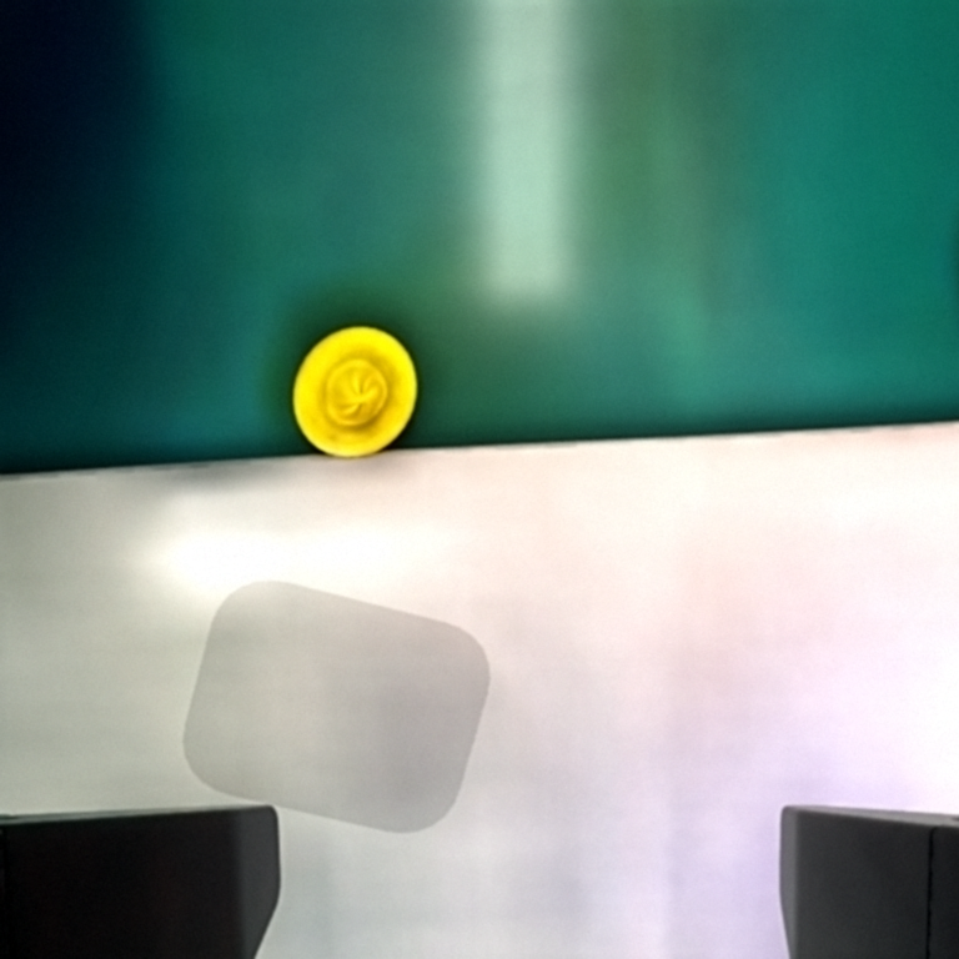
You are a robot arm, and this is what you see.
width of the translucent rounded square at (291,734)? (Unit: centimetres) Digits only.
4.4
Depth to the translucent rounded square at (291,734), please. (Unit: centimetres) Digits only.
21.1
